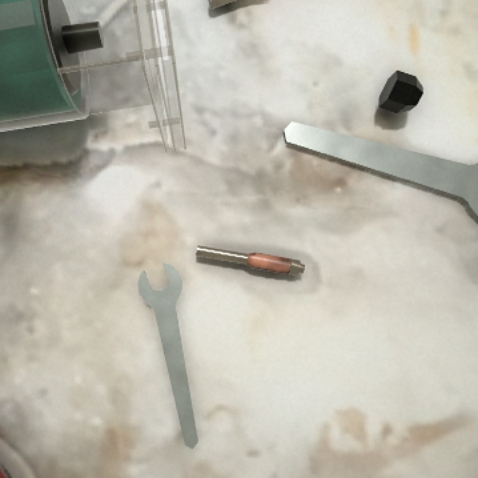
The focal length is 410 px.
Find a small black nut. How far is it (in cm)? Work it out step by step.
Location: (398, 91)
Endpoints: (384, 85), (417, 102)
Size in pixels = √((417 - 384)² + (102 - 85)²) = 37 px
True size ≈ 2.0 cm
Depth = focal length · true size / size in pixels = 410 · 2.0 / 37 = 22.2 cm
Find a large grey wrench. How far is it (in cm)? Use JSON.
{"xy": [476, 191], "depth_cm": 23.4}
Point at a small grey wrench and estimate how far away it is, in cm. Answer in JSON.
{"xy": [171, 336], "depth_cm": 22.7}
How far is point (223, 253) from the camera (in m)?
0.225
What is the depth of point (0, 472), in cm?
21.0
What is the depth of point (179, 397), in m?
0.225
